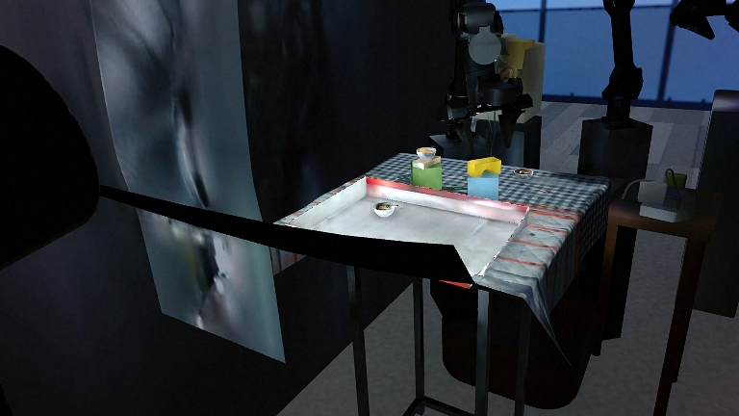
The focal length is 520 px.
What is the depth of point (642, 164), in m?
1.57
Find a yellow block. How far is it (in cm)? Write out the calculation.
Location: (491, 164)
Edges: (467, 169), (501, 164)
Apparent size = sqrt((501 - 467)^2 + (169 - 164)^2) = 34 px
Real size: about 6.6 cm
Depth = focal length * real size / apparent size = 520 * 6.6 / 34 = 100.9 cm
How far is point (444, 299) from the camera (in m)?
1.62
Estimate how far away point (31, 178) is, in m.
0.28
